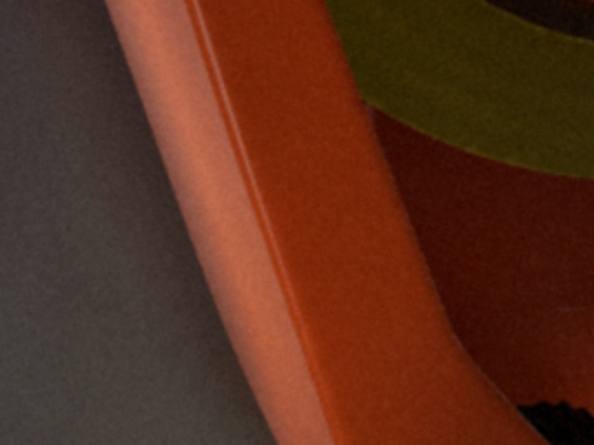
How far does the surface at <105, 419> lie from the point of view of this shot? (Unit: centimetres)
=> Looks like 18cm.
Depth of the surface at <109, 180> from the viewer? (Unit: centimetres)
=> It's roughly 17cm from the lens.
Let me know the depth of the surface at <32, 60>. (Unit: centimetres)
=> About 16cm from the camera.
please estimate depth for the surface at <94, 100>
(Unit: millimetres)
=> Maybe 168mm.
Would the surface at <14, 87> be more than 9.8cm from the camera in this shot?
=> yes
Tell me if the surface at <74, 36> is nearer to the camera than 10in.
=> yes
